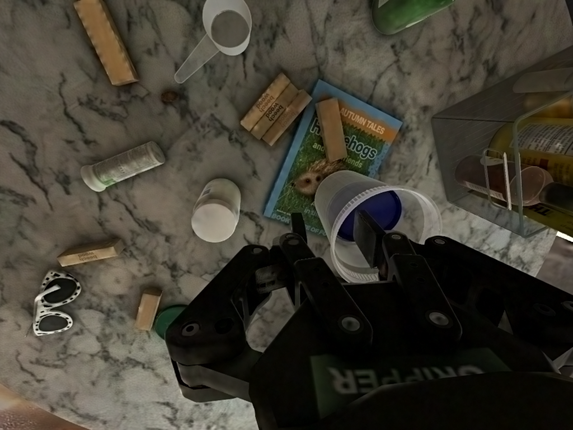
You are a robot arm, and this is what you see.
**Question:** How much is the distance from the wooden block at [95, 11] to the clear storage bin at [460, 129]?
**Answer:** 423 mm

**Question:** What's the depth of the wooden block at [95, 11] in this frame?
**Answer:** 256 mm

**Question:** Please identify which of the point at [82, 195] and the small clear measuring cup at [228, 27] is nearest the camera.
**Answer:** the small clear measuring cup at [228, 27]

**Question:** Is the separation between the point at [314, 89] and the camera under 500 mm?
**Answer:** yes

